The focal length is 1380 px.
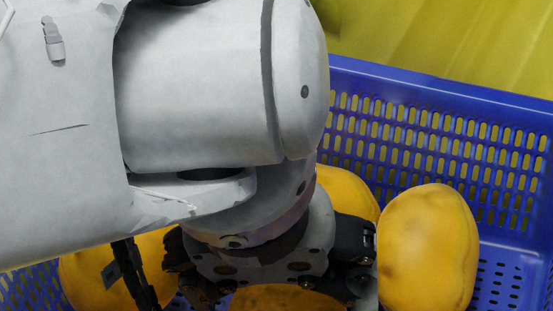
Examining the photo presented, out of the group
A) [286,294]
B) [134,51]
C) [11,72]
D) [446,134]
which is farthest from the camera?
[446,134]

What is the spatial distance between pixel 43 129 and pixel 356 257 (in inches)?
10.15

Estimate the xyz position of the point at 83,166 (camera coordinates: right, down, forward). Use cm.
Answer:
(-7.2, 0.4, 52.2)

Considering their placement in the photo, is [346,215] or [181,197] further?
[346,215]

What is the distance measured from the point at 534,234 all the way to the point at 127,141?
0.38 metres

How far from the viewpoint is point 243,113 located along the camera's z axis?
1.830 feet

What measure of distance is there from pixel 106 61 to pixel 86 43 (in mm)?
13

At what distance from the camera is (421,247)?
80.4cm

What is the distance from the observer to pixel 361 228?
2.395 feet

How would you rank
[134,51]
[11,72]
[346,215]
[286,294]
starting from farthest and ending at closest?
[286,294]
[346,215]
[134,51]
[11,72]

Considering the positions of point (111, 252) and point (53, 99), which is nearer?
point (53, 99)

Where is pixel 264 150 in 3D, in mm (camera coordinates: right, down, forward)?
(-5, -2, 570)

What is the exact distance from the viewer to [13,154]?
505 mm

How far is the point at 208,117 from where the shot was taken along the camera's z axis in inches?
22.05

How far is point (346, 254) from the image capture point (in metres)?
0.72

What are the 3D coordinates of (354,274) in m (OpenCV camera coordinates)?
(0.042, 0.064, 0.751)

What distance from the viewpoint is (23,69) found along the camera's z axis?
504 mm

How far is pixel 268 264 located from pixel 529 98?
205mm

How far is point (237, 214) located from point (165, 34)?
105 mm

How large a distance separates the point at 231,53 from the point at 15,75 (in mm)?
93

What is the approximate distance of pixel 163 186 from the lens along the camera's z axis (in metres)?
0.59

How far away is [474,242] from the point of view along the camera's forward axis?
823 millimetres
